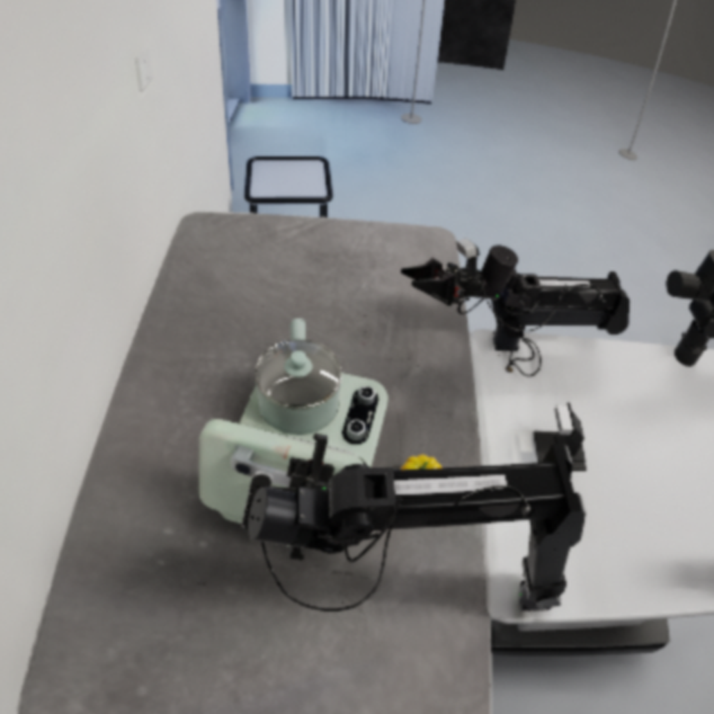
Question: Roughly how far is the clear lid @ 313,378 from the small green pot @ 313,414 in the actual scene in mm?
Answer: Approx. 65 millimetres

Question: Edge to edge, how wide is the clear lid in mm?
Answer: Approx. 156 millimetres

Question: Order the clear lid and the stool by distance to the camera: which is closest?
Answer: The clear lid

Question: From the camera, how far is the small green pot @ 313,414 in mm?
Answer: Approx. 1060 millimetres

